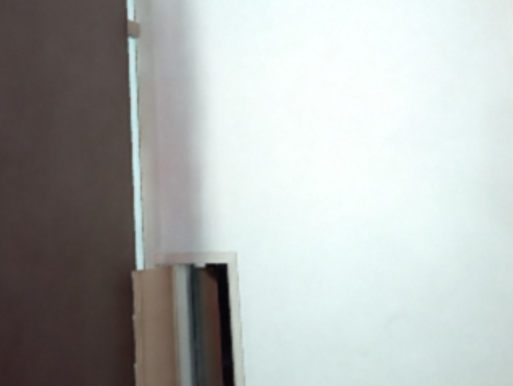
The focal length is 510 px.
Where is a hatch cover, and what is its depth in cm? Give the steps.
Position in the image: (162, 375)
Edge pixels: (134, 342), (193, 340)
Apparent size = √((193 - 134)² + (342 - 340)²) = 59 px
Physical size ≈ 7.0 cm
Distance = focal length × physical size / apparent size = 510 × 7.0 / 59 = 60.5 cm
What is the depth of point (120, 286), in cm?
61.2
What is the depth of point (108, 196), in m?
0.618
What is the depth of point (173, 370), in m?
0.612
